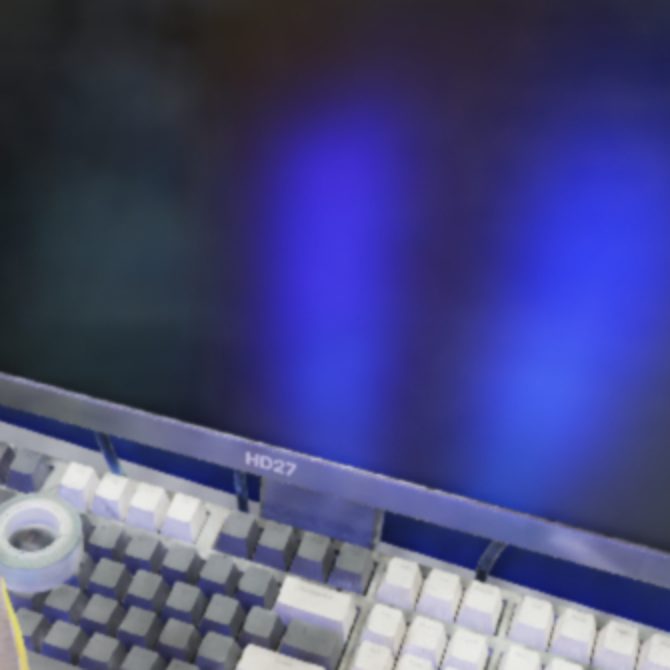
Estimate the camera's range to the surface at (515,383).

43 centimeters

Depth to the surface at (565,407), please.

43 centimeters

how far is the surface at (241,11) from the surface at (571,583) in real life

39 centimeters

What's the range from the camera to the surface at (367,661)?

56 centimeters

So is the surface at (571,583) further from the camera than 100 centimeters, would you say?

no

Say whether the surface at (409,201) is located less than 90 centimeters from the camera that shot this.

yes

